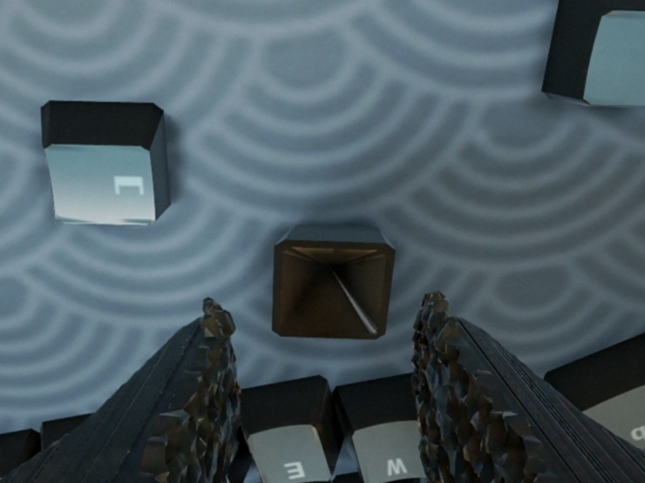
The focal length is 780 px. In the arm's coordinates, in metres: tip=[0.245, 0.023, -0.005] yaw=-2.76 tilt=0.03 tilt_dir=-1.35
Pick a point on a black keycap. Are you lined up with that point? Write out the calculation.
Black keycap: pixel (346, 266)
Spot straight below the gripper: (323, 255)
Gap right in the image ≈ 0.003 m
Gap up in the image ≈ -0.003 m
Image right, in the arm's axes = (cos(yaw), sin(yaw)) = (cos(-2.76), sin(-2.76)) = (-0.928, -0.372)
Image up, in the arm's axes = (-sin(yaw), cos(yaw)) = (0.372, -0.928)
Move = gap right × image right + gap up × image up = 0.003 × (-0.928, -0.372) + (-0.003) × (0.372, -0.928) = (-0.004, 0.002) m
Target = tip + move = (0.245, 0.023) + (-0.004, 0.002) = (0.241, 0.025) m
Distance to move = √((-0.004)² + 0.002²) = 0.004 m
Lined up (within 0.02 m)? 0.004 < 0.02, so yes
